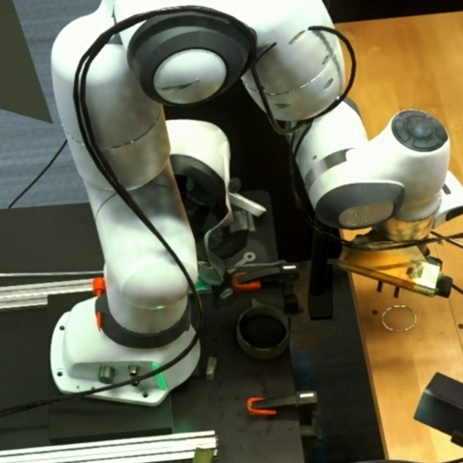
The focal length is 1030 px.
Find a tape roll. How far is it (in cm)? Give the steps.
Position in the image: (255, 312)
Endpoints: (238, 319), (288, 344)
Size in the image = √((288 - 238)² + (344 - 319)²) = 56 px
True size ≈ 8.7 cm
Distance = focal length · true size / size in the image = 1030 · 8.7 / 56 = 160.0 cm
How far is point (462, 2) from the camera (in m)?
1.988
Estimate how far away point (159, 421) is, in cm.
149.9
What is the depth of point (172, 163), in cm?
158.9
